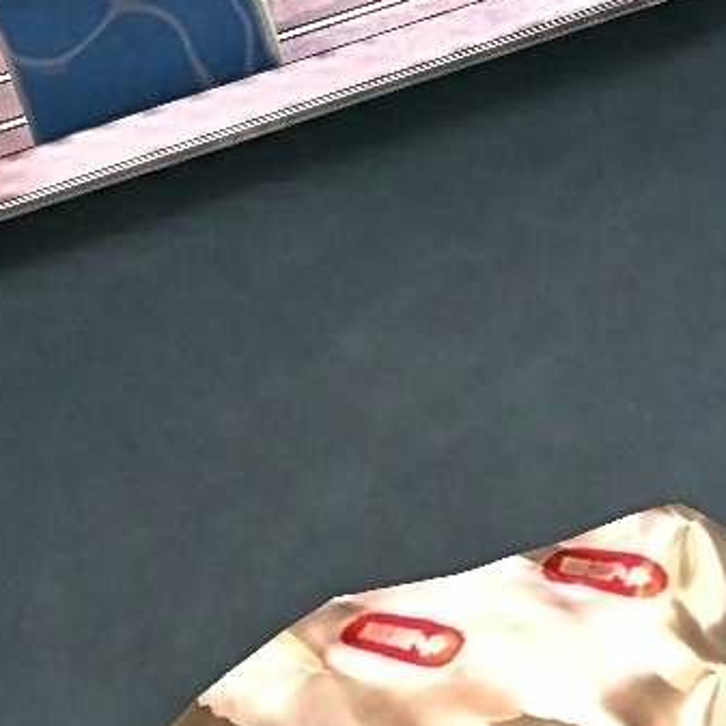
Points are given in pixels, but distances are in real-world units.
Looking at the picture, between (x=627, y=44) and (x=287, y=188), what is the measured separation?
0.074 metres

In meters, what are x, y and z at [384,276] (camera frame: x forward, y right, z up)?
(0.355, 0.004, 0.016)

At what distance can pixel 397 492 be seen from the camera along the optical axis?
0.326 m

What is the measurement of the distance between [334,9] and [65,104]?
0.062m

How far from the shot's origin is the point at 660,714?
0.241 meters

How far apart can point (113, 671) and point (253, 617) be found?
24 millimetres

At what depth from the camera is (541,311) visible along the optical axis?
1.136 feet

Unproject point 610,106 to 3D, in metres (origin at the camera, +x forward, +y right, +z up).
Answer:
(0.374, 0.047, 0.049)

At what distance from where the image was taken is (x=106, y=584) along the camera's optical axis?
1.055ft

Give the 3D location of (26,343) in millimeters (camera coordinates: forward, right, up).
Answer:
(354, -60, 3)

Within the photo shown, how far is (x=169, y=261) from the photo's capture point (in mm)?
362

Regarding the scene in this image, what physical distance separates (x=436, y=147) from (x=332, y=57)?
2.7 cm

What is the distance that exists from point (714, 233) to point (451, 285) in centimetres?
4.9

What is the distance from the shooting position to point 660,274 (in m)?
0.348

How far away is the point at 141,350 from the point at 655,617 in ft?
0.425

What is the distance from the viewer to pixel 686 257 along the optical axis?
1.148 ft

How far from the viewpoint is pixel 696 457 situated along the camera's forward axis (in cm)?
32.4

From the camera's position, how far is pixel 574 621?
254mm
